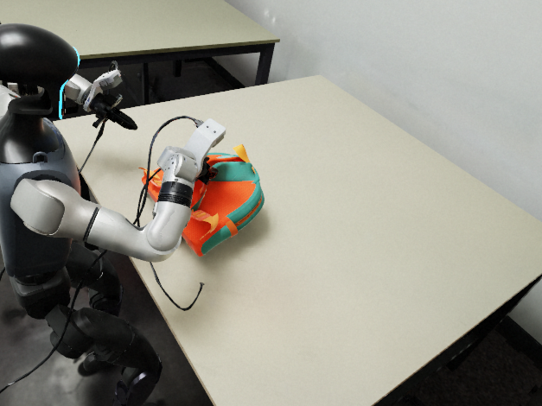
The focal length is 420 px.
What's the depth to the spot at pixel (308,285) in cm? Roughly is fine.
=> 98 centimeters
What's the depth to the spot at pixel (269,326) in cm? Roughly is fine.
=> 87 centimeters
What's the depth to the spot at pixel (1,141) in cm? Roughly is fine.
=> 67 centimeters
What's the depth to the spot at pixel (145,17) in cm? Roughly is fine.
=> 210 centimeters
